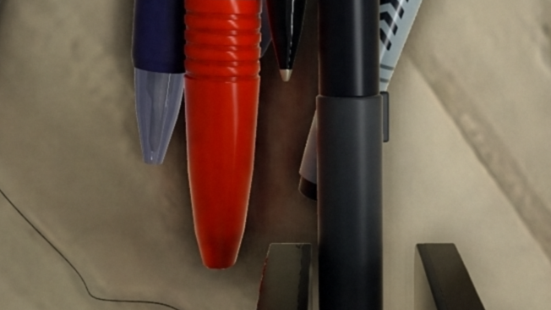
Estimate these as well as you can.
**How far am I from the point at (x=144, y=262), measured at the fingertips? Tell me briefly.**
It's 48 millimetres.

